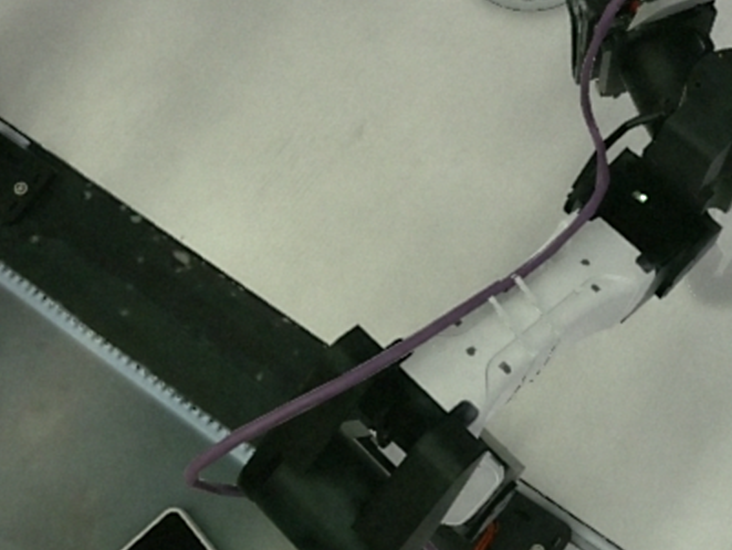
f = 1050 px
lens-to-spot at column 302, row 68 distance	1.069 m
the spot at column 428, row 11 camera range	1.066 m
distance between the spot at column 362, row 530 and the spot at column 152, row 134	0.649 m
the spot at column 176, row 357 depth value	0.994 m
depth excess of the spot at column 183, row 448 over the spot at column 362, row 530	0.452 m
the spot at column 128, row 216 distance from viewpoint	1.053 m
the spot at column 302, row 68 to the spot at column 183, row 448 straight line	0.391 m
the spot at column 152, row 134 depth	1.073 m
